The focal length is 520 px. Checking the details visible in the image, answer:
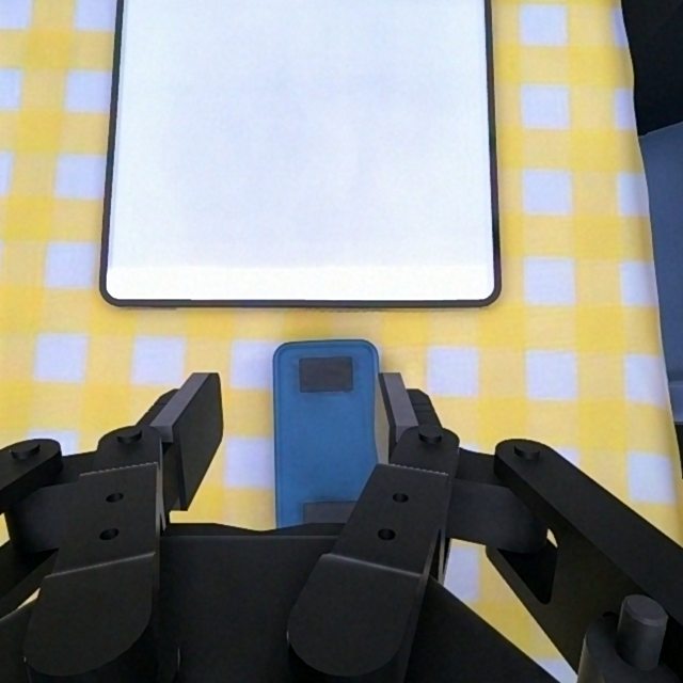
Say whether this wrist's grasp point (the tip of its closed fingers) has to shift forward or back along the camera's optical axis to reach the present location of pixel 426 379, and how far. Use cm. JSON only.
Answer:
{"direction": "forward", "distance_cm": 14.4}

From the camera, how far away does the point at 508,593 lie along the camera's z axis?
278 mm

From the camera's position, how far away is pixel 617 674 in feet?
0.211

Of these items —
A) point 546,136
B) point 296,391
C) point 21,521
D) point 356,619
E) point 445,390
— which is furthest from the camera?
point 546,136

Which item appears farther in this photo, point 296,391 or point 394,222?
point 394,222

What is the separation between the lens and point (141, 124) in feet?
1.012

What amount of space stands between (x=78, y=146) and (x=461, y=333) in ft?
0.833

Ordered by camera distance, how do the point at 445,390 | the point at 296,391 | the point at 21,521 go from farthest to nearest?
the point at 445,390 > the point at 296,391 > the point at 21,521

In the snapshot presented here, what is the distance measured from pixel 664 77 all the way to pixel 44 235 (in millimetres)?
608

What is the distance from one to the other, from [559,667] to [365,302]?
22.0cm

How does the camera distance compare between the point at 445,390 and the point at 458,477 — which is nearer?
the point at 458,477

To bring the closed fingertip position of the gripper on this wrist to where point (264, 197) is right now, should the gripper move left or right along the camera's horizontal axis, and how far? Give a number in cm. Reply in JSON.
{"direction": "left", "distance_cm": 3.2}

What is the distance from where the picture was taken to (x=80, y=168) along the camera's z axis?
31.0cm

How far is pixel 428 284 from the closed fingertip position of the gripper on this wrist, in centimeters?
16.7

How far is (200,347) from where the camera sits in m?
0.296

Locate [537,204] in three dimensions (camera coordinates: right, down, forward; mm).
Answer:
(116, -81, 307)

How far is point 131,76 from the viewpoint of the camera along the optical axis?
1.026 ft

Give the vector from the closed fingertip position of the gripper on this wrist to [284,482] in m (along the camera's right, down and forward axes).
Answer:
(-0.016, 0.052, 0.114)

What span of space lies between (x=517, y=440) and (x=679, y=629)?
0.152ft

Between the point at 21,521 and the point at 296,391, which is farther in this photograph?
the point at 296,391

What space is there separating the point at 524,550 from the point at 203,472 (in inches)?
3.12

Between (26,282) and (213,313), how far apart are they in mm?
111

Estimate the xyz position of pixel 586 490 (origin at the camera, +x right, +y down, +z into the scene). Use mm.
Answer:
(42, 26, 89)

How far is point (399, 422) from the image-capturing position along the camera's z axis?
0.117 m

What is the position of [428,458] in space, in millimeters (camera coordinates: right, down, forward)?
(17, 22, 100)

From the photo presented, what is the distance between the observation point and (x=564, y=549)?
3.27 inches

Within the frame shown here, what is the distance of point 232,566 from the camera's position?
0.073m
